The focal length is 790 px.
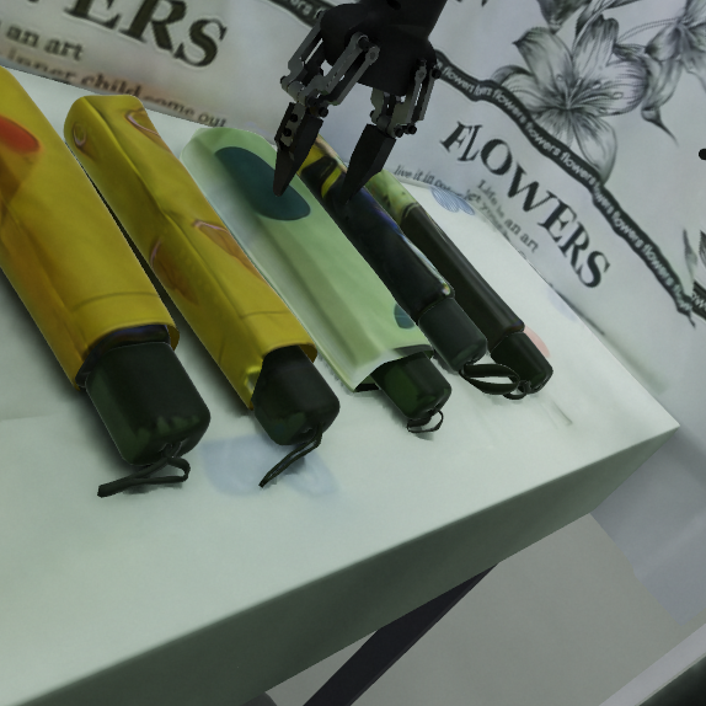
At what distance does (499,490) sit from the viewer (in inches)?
20.08

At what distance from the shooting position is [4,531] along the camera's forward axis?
0.300 meters

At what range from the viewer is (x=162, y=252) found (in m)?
0.449

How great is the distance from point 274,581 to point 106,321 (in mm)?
136

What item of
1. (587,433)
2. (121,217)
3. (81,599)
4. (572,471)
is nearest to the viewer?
(81,599)

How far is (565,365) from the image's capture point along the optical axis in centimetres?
74.4

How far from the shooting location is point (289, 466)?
0.412m

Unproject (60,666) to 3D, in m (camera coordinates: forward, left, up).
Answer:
(0.274, 0.096, -0.104)

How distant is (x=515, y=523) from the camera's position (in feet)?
1.979

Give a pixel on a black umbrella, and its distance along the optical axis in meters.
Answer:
(416, 388), 0.492 meters

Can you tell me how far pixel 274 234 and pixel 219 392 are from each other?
151mm

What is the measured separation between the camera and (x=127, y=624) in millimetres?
298

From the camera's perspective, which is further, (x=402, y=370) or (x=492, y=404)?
(x=492, y=404)

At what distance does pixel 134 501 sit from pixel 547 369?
395 mm

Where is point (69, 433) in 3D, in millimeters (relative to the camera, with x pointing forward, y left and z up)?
(350, 120, -34)

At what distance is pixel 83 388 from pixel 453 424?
0.837 feet

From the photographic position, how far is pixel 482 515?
0.497 metres

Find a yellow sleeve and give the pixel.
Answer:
(102, 279)

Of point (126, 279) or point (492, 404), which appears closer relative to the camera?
point (126, 279)
